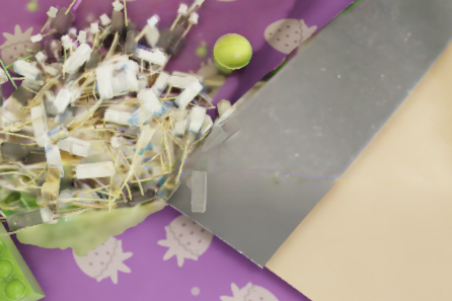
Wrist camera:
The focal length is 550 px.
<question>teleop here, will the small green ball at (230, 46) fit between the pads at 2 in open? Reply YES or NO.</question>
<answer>YES</answer>
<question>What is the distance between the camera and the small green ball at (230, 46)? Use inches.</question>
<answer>17.2 in</answer>
